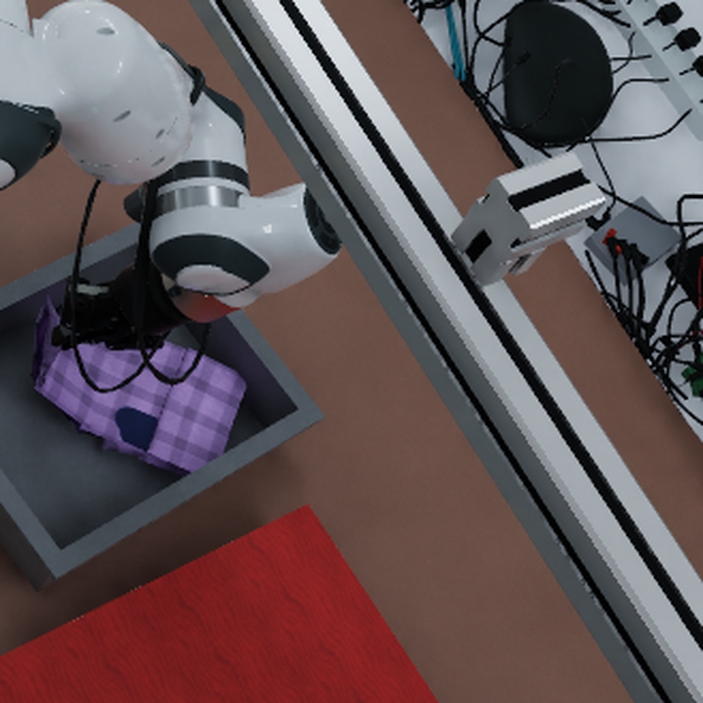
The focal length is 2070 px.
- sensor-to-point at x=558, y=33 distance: 2.78 m
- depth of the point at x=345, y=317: 2.42 m
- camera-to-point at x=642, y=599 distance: 0.89 m
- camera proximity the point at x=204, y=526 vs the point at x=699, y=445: The point at x=204, y=526
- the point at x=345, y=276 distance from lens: 2.46 m
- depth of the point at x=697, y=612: 0.90 m
